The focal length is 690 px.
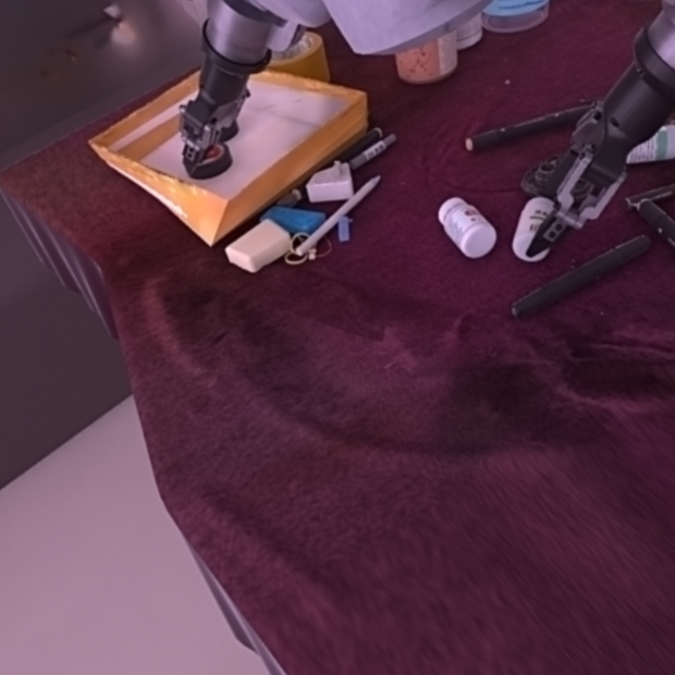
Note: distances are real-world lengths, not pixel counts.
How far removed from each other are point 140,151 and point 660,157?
647 mm

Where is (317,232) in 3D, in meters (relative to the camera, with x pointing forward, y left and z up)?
(0.733, 0.021, 0.110)

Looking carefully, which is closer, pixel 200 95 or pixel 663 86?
pixel 663 86

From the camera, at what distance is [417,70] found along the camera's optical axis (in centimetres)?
92.8

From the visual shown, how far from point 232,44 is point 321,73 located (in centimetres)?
32.2

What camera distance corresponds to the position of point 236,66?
692 millimetres

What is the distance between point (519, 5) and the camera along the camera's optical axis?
38.02 inches

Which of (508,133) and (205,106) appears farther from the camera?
(508,133)

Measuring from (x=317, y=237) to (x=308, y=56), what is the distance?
1.144ft

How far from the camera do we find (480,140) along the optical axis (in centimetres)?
79.5

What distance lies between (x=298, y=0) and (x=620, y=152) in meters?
0.27

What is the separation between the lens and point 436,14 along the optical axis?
0.968 ft

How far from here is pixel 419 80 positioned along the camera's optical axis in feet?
3.07

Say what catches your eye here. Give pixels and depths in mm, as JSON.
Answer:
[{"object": "black marker", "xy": [583, 275], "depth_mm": 605}, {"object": "white medicine bottle", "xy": [470, 224], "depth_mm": 652}, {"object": "white rounded block", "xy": [255, 250], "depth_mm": 713}, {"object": "white power adapter", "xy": [328, 183], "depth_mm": 774}]

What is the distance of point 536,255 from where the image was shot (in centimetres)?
62.8

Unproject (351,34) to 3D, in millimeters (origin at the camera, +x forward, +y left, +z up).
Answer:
(321, -6, 138)

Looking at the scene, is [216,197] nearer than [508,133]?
Yes

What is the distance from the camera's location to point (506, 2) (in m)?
0.97
